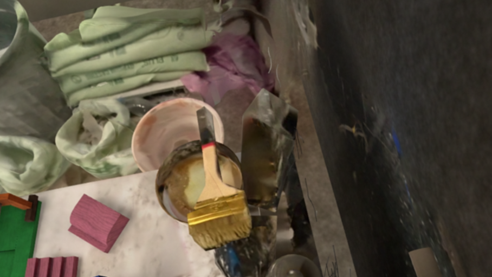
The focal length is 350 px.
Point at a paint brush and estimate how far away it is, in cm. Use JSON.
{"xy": [217, 225], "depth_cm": 54.1}
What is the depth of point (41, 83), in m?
1.420
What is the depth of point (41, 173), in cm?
148.6
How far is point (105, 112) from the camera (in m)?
1.525
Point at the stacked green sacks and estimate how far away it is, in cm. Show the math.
Location: (129, 56)
Edges: (54, 79), (206, 54)
Span in the image = √((206 - 54)² + (79 - 54)²) = 154 px
True span ≈ 63.9 cm
Depth = focal length · true span / span in the image = 350 · 63.9 / 154 = 145.2 cm
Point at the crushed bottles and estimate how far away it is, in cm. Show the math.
Location: (260, 144)
Edges: (241, 146), (292, 153)
Span in the image = √((292 - 241)² + (153 - 146)²) = 51 px
True span ≈ 10.2 cm
Depth = focal length · true span / span in the image = 350 · 10.2 / 51 = 70.0 cm
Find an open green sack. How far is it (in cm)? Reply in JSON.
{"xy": [34, 160], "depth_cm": 146.2}
